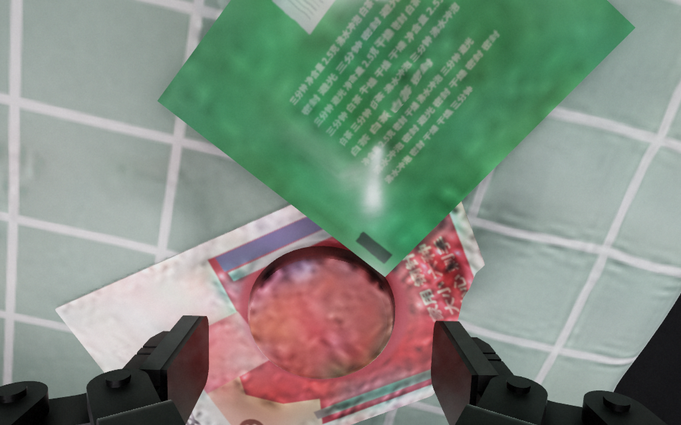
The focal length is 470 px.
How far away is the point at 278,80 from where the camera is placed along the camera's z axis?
13.4 cm

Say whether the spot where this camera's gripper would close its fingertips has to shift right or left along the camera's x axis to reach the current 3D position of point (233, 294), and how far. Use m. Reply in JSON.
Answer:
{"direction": "left", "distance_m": 0.031}

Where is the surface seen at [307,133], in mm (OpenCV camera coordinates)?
(-10, -23, 139)

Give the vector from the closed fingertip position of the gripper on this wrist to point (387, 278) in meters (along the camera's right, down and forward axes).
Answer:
(0.022, -0.019, 0.014)

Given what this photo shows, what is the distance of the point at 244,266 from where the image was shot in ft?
0.524

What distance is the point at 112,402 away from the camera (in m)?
0.092

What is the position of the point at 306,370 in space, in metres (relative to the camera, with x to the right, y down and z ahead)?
(-0.012, 0.056, 0.167)

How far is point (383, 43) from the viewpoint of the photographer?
5.08 inches

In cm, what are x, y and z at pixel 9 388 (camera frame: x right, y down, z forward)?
(-6.5, 3.5, 9.3)

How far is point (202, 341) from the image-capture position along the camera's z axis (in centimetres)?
13.9

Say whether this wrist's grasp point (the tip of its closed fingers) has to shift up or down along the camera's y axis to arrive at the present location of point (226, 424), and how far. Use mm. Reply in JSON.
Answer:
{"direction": "down", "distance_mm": 41}

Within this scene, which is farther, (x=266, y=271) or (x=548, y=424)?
(x=266, y=271)

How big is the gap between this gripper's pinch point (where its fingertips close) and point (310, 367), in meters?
0.023

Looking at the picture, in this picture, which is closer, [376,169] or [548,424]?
[548,424]

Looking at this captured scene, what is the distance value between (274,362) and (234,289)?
0.030 meters

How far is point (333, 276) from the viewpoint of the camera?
15.4cm

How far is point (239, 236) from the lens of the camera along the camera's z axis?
0.511 feet

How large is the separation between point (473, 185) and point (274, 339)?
0.275 ft

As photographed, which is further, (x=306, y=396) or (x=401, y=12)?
(x=306, y=396)

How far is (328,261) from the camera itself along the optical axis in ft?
0.498

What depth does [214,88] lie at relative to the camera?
0.137 m

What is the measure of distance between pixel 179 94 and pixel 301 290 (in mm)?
71

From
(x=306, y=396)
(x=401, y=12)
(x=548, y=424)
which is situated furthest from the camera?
(x=306, y=396)

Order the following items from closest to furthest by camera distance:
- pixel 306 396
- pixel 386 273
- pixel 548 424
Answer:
pixel 548 424
pixel 386 273
pixel 306 396

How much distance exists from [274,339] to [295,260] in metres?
0.031

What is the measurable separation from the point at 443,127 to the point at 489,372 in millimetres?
68
